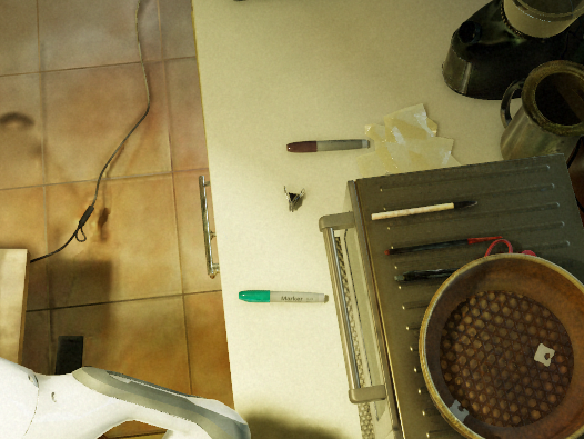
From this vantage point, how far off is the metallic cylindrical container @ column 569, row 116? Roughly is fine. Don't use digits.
One hundred fifty-five centimetres.

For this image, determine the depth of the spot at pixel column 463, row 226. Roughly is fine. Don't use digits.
One hundred twenty-eight centimetres.

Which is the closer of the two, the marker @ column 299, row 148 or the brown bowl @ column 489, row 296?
The brown bowl.

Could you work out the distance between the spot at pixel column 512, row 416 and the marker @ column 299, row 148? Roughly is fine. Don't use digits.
Sixty centimetres.

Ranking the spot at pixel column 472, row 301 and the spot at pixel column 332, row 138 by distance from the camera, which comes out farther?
The spot at pixel column 332, row 138.

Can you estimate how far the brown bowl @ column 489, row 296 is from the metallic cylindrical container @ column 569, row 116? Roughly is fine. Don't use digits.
Forty-seven centimetres.

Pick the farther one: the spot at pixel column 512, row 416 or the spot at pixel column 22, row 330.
The spot at pixel column 22, row 330.

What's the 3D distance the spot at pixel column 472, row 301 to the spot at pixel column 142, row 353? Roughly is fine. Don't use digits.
One hundred thirty-six centimetres.

